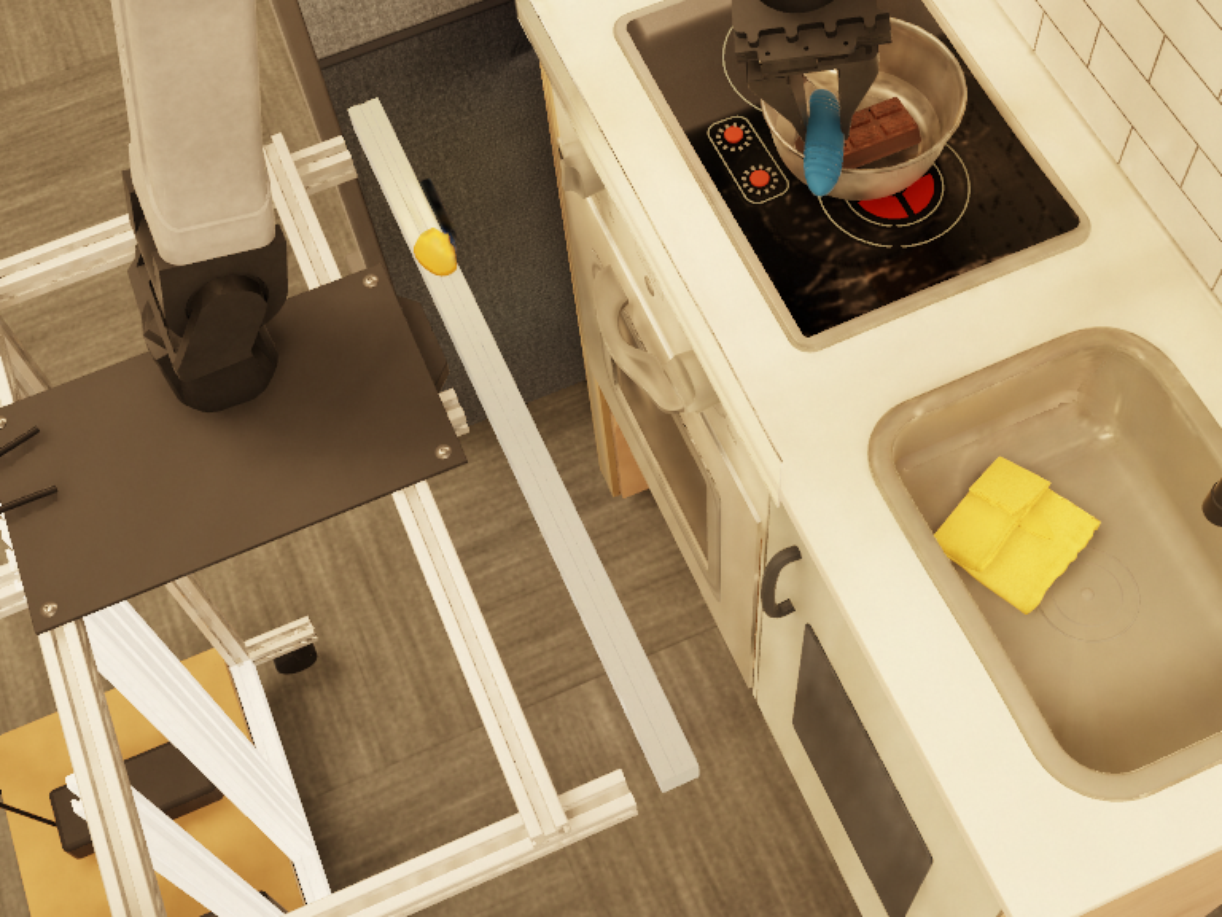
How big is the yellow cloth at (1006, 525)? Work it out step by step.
Physical size ≈ 7.0 cm
Opposite edges: (967, 495), (1064, 570)
Size in pixels = √((1064 − 967)² + (570 − 495)²) = 123 px
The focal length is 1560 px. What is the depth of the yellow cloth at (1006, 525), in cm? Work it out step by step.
Depth = focal length × physical size ÷ size in pixels = 1560 × 7.0 ÷ 123 = 88.8 cm
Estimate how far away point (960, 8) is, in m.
1.00
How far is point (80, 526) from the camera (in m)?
0.83
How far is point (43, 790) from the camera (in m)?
1.42
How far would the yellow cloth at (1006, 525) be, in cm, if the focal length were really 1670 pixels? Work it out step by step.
Depth = focal length × physical size ÷ size in pixels = 1670 × 7.0 ÷ 123 = 95.0 cm
